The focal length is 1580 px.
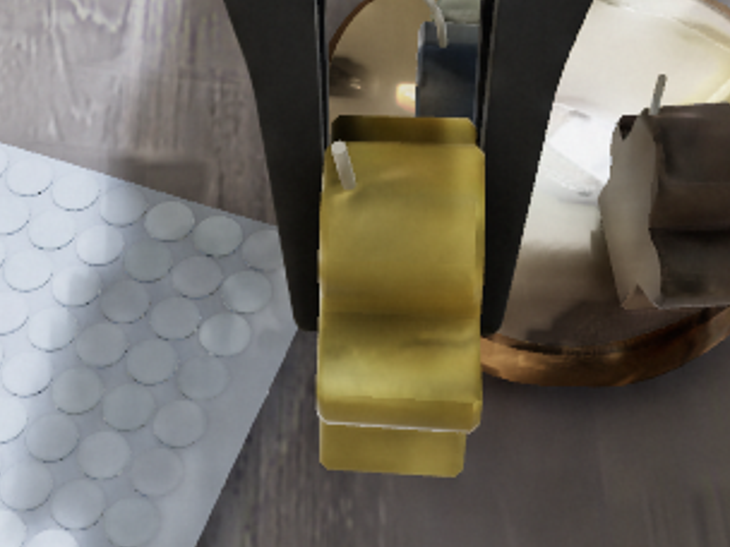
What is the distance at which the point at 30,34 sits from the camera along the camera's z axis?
14.44 inches

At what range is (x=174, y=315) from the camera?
31.8 cm

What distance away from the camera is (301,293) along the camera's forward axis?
196mm

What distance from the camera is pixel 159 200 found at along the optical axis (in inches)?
13.21

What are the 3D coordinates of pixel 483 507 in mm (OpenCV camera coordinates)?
(22, 44, 298)

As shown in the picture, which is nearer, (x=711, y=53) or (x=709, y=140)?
(x=709, y=140)

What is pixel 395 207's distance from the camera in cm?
17.7

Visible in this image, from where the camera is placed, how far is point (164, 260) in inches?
12.82

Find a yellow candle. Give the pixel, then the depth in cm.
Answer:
[375,329], 18.4 cm

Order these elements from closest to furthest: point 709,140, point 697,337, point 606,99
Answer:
1. point 709,140
2. point 697,337
3. point 606,99

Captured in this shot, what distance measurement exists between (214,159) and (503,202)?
16.2 centimetres

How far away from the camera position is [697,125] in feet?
0.893

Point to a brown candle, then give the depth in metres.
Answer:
[678, 241], 0.276 metres

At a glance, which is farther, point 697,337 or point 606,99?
point 606,99

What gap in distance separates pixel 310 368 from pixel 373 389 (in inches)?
5.32

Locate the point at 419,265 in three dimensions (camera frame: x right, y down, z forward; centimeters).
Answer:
(0.6, -0.1, 17.7)

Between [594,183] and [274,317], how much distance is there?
7.1 centimetres

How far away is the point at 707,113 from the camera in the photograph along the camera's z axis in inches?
10.84

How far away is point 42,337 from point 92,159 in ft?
0.161
